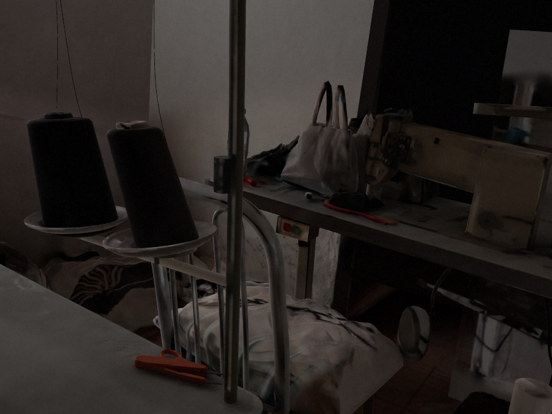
The camera's distance to the thread stand at (125, 247) comes out to 0.7 m.
The picture puts the black thread cone at (155, 176) at a depth of 0.6 m.
The black thread cone at (155, 176) lies at a distance from the point at (278, 407) of about 0.8 m.
Depth comparison of the point at (118, 288) and the white cylinder at (533, 392): the farther is the point at (118, 288).
